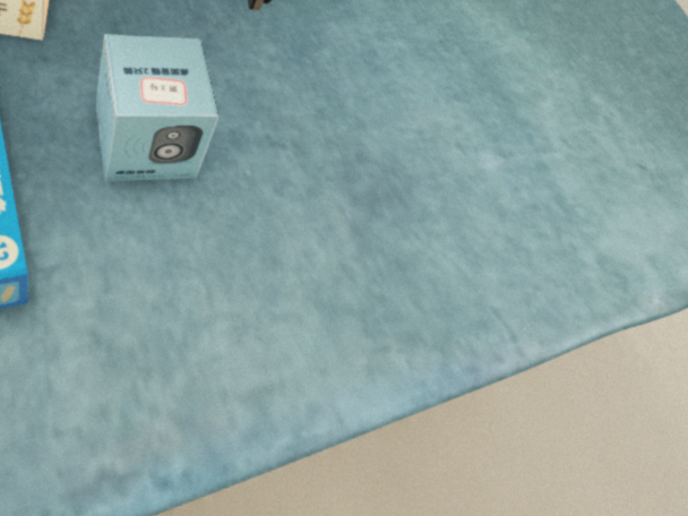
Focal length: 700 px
Figure out whether the small light blue box at (169, 80) or the spot at pixel (622, 446) is nearer the camera.
=> the small light blue box at (169, 80)
the depth at the spot at pixel (450, 439)?
=> ~1.38 metres
Say the depth of the spot at pixel (605, 484).
=> ~1.47 metres
